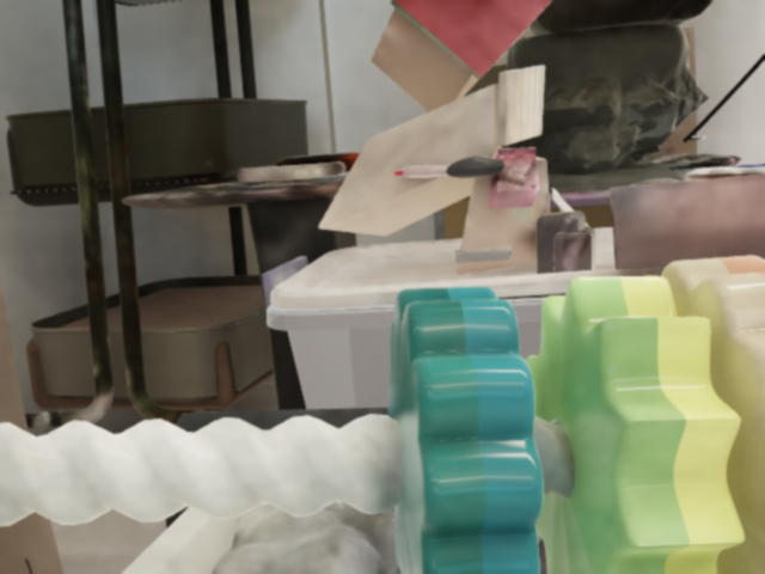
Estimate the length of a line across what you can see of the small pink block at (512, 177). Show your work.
Physical size ≈ 3.8 cm
Edge pixels: (490, 179), (537, 176)
Size in pixels = √((537 - 490)² + (179 - 176)²) = 47 px
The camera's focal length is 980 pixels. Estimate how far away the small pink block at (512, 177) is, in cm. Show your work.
Distance from the camera = focal length × physical size / size in pixels = 980 × 3.8 / 47 = 79.2 cm
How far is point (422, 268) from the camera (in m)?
0.915
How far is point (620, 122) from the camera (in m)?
1.179
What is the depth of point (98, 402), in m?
1.229
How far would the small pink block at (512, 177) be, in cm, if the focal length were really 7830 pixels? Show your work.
Distance from the camera = focal length × physical size / size in pixels = 7830 × 3.8 / 47 = 633.1 cm
